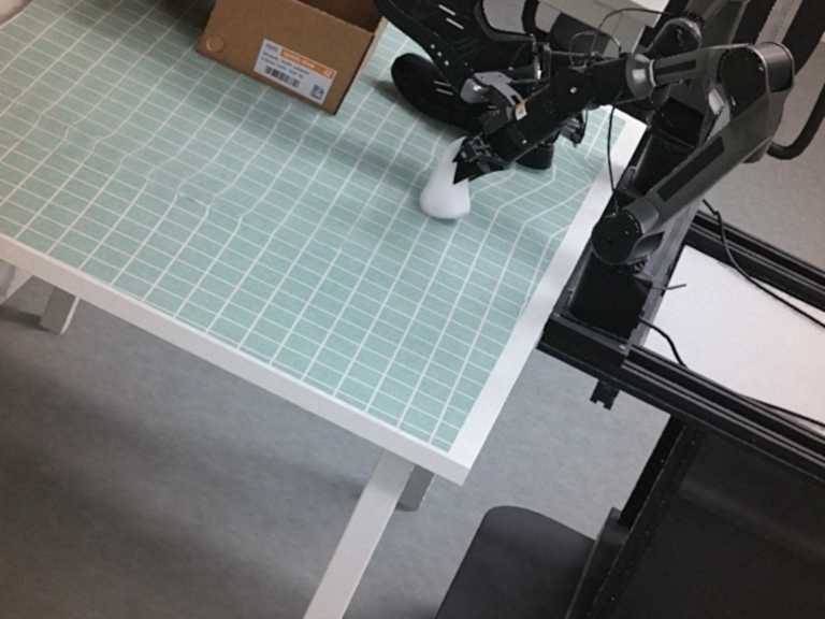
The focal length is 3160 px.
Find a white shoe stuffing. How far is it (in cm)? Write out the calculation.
Pixel: (431, 203)
Edges: (441, 152), (445, 217)
Size in the image = sqrt((445 - 441)^2 + (217 - 152)^2) = 65 px
Actual size: about 8.6 cm
Distance = focal length * actual size / size in the image = 3160 * 8.6 / 65 = 418.1 cm
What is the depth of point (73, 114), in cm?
397.2
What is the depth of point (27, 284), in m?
5.277
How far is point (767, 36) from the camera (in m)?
4.184
